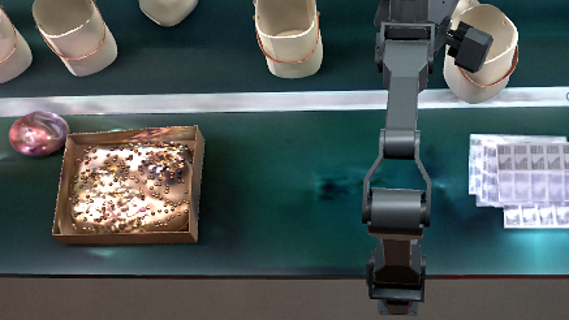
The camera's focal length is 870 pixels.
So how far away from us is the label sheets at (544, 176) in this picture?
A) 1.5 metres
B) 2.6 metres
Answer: A)
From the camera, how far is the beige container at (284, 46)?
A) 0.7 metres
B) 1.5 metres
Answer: B)
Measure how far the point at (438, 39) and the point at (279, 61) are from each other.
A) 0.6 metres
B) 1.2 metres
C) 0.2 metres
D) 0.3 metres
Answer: D)
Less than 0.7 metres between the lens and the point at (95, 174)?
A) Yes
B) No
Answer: B)
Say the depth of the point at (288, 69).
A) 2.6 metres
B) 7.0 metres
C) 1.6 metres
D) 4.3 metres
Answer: C)
